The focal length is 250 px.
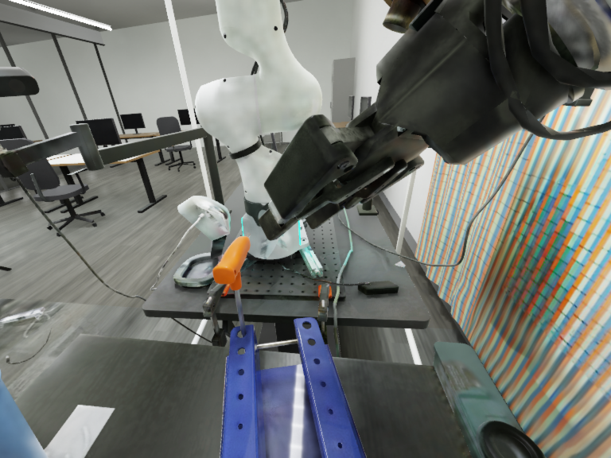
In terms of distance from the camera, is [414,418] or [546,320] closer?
[414,418]

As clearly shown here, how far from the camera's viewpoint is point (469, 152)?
0.135 metres

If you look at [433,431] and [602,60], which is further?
[433,431]

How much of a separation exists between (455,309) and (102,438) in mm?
1563

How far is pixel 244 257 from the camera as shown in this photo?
0.242m

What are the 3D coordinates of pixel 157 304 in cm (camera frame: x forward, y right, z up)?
(52.3, -34.2, -16.9)

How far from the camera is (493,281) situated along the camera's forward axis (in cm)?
117.0

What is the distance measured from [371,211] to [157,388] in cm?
78.0

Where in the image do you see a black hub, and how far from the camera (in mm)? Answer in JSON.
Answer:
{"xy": [386, 289], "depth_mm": 555}

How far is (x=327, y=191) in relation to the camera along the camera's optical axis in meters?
0.163

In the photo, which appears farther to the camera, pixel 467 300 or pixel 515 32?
pixel 467 300

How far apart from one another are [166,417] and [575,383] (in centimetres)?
108.8

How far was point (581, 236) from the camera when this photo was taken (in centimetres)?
81.6

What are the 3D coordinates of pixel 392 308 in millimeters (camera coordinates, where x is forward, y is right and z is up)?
(527, 159, -155)

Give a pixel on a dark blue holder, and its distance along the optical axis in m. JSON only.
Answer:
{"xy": [313, 401], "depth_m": 0.205}

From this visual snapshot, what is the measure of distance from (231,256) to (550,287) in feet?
3.537

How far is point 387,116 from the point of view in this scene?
130 millimetres

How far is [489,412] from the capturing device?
1.051 metres

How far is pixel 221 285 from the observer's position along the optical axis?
0.535m
